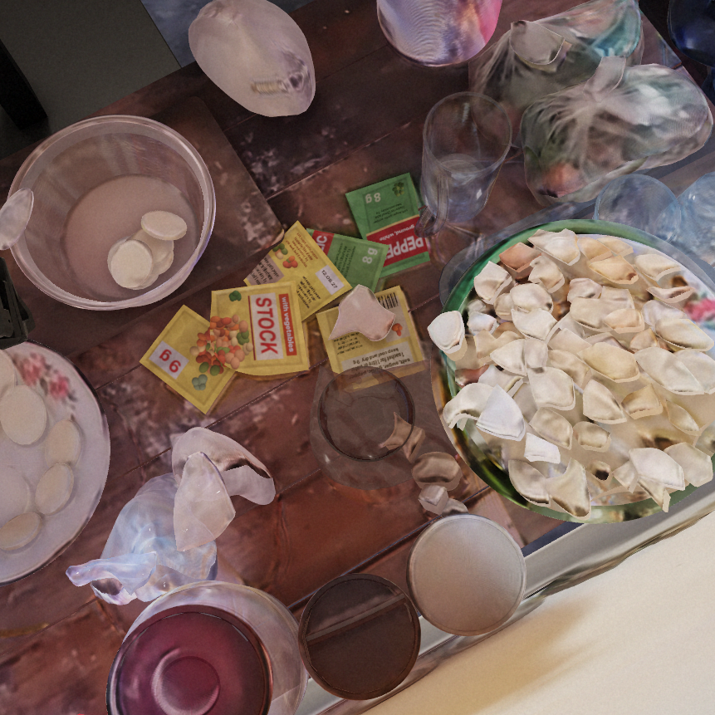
Query: The green seasoning sachet at (383, 214) further away than the wonton at (506, 410)? True or false?
Result: True.
Query: The point at (387, 640) further away than the point at (137, 22)? True or false?
Result: False.
Query: The point at (66, 435) further away than the point at (243, 669)? True or false?
Result: True.
Query: The point at (209, 659) further away than the point at (460, 472)? True or false?
Result: False.
Query: Not the pixel distance, the real one: how far is the green seasoning sachet at (383, 214) from the wonton at (506, 410)? In cm, please.
Result: 28.5 centimetres.
Query: Camera-to-point at (208, 367) range? In cm, please.
Result: 83.4 centimetres.
